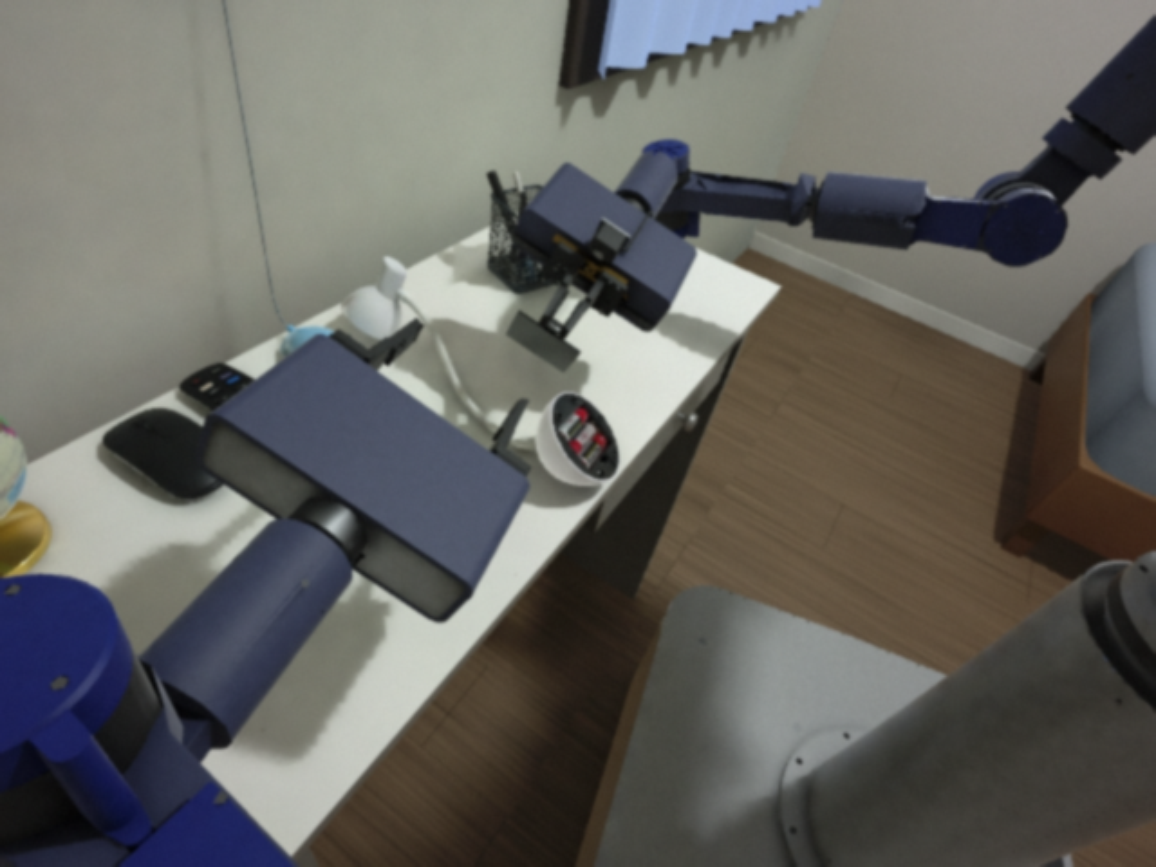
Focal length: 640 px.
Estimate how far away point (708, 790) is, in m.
0.83
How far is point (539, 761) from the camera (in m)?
1.12
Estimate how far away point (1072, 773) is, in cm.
49.7
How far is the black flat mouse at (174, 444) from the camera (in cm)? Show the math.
Physical size ≈ 6.1 cm
Edges: (149, 480), (191, 421)
Apparent size = √((191 - 149)² + (480 - 421)²) = 72 px
Distance = focal length · physical size / apparent size = 640 · 6.1 / 72 = 54.2 cm
